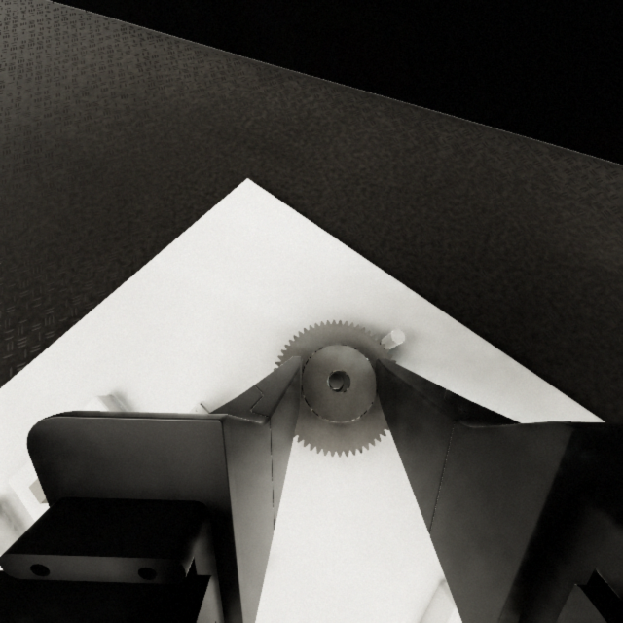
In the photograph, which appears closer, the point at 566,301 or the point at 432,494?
the point at 432,494

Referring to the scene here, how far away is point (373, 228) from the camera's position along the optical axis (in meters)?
0.174

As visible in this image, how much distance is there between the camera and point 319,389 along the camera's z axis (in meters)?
0.102

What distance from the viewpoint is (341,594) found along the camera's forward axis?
10.5cm

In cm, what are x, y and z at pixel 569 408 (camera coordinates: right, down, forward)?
(14.0, 5.2, 12.8)

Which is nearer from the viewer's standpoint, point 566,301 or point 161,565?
point 161,565

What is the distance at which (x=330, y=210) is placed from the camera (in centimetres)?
18.0

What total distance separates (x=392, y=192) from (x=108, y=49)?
1.080 feet

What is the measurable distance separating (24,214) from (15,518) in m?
0.199

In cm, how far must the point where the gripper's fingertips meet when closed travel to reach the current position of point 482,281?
12.6

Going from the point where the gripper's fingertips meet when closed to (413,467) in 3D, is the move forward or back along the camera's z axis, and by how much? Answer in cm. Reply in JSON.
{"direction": "back", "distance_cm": 3.5}

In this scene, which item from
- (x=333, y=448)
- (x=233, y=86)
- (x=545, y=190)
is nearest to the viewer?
(x=333, y=448)

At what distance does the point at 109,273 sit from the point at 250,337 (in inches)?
4.48

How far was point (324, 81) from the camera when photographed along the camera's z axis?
22.6 cm

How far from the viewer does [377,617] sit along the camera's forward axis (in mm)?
102

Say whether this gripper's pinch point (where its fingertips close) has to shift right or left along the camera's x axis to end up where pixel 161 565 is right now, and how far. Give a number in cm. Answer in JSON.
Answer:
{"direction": "left", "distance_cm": 2.9}

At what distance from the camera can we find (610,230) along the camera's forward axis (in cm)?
17.2

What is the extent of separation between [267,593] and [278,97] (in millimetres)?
342

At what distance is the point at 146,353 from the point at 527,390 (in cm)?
21.7

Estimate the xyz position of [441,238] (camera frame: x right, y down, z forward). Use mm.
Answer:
(94, -53, 171)

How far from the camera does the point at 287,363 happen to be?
0.308 feet

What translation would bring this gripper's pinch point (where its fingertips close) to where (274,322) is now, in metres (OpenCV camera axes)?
(-0.032, -0.019, 0.037)

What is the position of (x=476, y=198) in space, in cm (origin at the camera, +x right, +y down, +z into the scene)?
(12.6, -8.7, 18.2)

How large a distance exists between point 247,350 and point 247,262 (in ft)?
0.194

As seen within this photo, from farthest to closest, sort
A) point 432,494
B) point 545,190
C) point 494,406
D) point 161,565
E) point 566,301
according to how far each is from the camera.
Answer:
point 545,190 > point 566,301 > point 494,406 > point 432,494 > point 161,565

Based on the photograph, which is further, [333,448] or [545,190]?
[545,190]

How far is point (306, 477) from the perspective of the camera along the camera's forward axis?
119 millimetres
